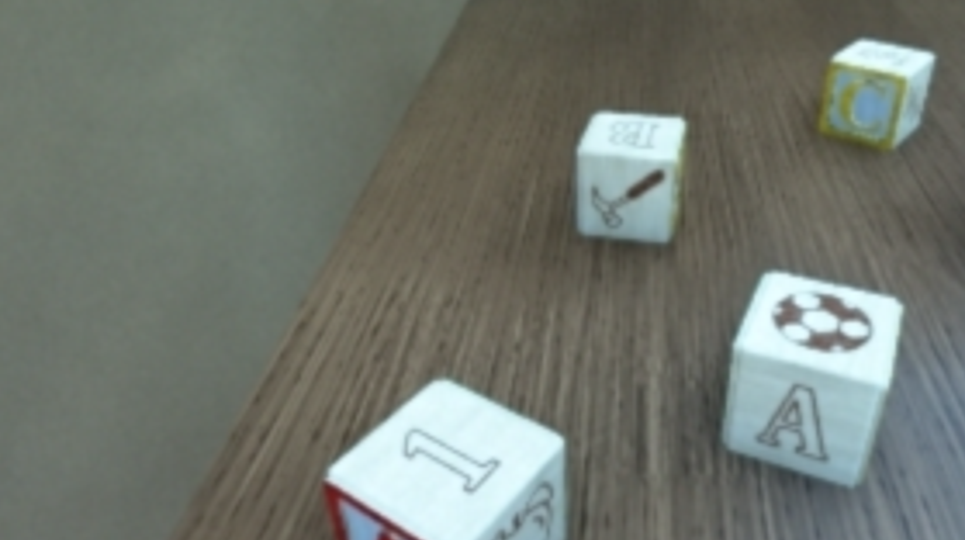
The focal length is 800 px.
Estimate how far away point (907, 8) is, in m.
0.454
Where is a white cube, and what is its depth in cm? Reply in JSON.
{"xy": [793, 417], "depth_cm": 16.2}
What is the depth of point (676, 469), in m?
0.170
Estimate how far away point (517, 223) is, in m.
0.258
